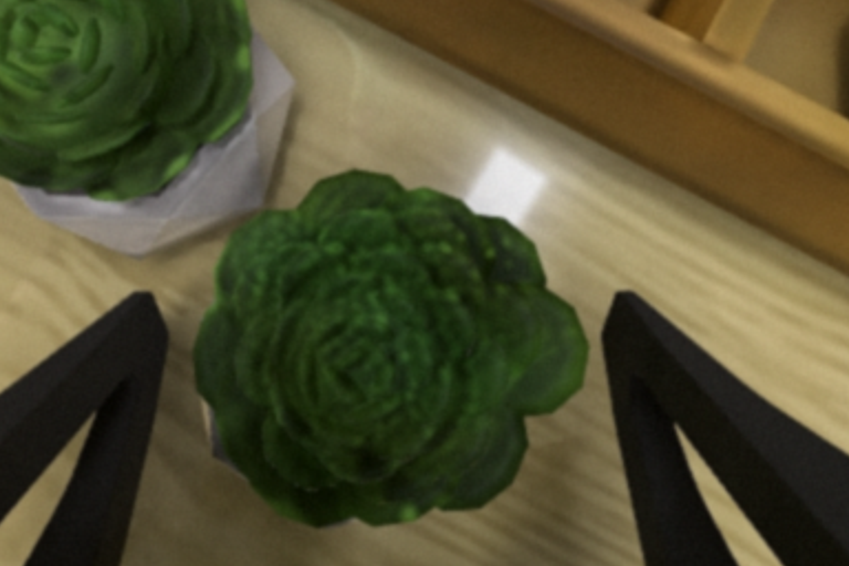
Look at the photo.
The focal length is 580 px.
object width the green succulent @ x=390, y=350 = 6.4 centimetres
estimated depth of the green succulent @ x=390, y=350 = 9.6 centimetres
